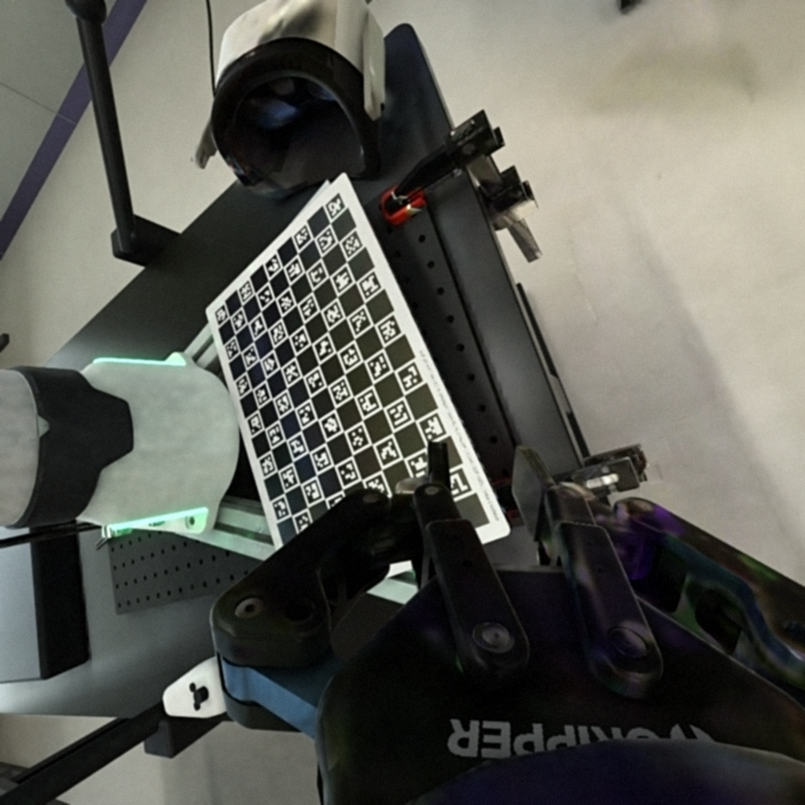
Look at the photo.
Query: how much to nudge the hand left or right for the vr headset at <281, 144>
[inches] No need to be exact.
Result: Left: 7 in.
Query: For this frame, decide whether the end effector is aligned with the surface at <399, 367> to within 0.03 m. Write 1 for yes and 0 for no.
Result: 0
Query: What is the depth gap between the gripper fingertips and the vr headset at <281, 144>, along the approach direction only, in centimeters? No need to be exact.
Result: Around 32 cm.
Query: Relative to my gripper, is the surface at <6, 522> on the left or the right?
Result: Left.
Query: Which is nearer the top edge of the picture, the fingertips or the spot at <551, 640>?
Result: The fingertips.
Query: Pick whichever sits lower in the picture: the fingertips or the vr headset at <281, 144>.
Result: The fingertips.
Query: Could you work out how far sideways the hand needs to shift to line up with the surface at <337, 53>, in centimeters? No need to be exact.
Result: Left: 9 cm.
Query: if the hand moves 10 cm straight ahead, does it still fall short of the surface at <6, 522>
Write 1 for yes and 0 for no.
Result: 0
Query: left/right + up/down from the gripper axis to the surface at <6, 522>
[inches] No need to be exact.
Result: Left: 12 in; down: 3 in.
